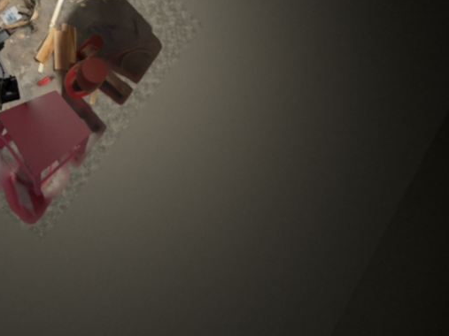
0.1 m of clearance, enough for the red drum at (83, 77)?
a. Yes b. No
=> b
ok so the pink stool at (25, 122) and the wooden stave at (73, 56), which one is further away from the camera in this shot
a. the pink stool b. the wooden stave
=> b
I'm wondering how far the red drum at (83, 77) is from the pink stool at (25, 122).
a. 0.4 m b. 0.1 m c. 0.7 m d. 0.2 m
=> a
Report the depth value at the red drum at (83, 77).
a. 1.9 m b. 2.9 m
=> b
